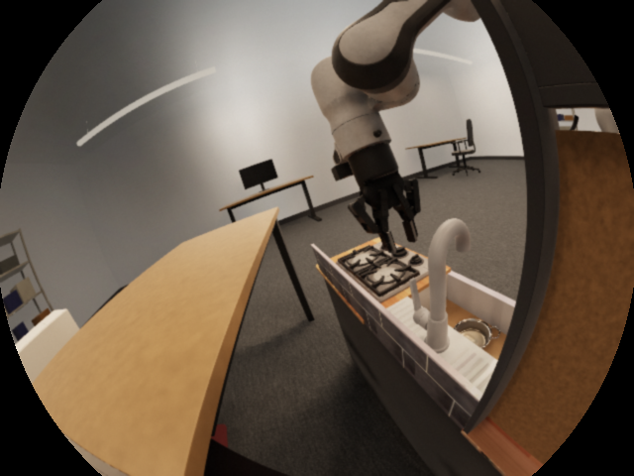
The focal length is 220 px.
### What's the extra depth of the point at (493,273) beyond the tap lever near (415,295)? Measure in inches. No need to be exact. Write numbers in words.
twenty-eight inches

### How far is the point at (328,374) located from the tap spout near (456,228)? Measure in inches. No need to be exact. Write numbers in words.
thirty-six inches

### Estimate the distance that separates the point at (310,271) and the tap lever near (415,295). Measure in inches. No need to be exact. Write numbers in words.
sixty-five inches

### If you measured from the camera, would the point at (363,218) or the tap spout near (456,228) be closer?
the tap spout near (456,228)

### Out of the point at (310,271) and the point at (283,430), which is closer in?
the point at (283,430)

